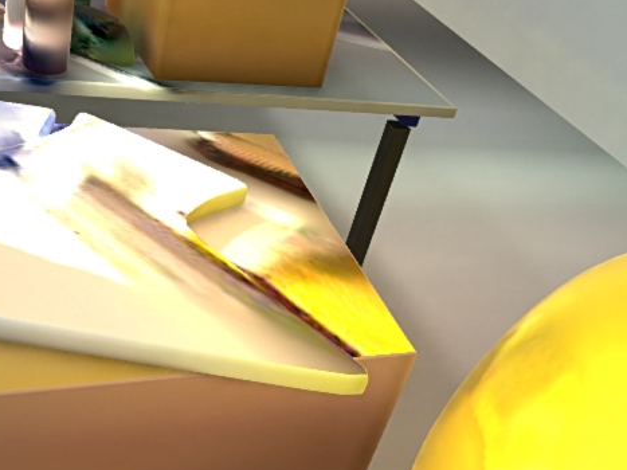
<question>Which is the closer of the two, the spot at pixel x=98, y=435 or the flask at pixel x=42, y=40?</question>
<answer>Looks like the spot at pixel x=98, y=435.</answer>
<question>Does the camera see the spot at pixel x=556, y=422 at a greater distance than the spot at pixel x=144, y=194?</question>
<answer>nope</answer>
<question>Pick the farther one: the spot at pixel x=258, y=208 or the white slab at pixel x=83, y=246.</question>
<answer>The spot at pixel x=258, y=208, by depth.</answer>
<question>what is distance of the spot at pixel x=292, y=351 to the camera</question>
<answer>I'd say 77.3 centimeters.</answer>
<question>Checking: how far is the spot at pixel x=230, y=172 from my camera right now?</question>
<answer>Approximately 108.6 centimeters.</answer>
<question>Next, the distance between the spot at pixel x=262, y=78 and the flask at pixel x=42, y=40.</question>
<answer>~34.0 centimeters</answer>
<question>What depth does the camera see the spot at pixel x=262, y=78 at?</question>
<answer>The spot at pixel x=262, y=78 sits about 125.6 centimeters away.</answer>
